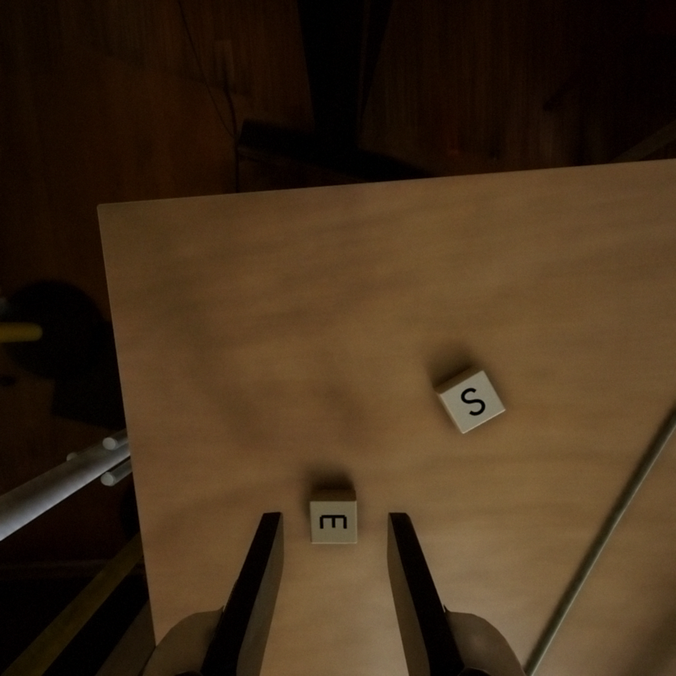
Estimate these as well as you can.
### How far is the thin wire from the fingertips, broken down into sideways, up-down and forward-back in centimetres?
right 12.8, then up 2.2, then forward 1.2

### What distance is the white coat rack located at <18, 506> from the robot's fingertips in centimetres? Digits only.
36.3

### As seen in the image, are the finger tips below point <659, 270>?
yes

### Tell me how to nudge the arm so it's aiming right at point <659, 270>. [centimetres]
right 12.6, then up 9.5

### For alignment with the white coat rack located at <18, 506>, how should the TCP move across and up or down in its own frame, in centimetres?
left 31.7, then down 10.7

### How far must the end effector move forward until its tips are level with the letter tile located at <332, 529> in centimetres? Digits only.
1.0

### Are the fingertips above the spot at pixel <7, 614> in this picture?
yes

